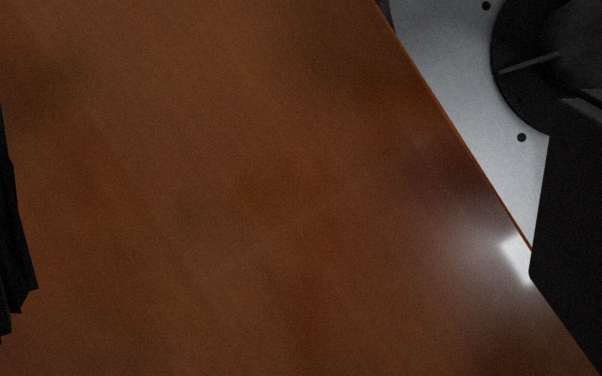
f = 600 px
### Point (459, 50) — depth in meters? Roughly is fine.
approximately 0.83 m

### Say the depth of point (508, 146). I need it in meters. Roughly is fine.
approximately 0.84 m

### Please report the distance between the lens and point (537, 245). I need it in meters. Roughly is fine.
approximately 0.09 m

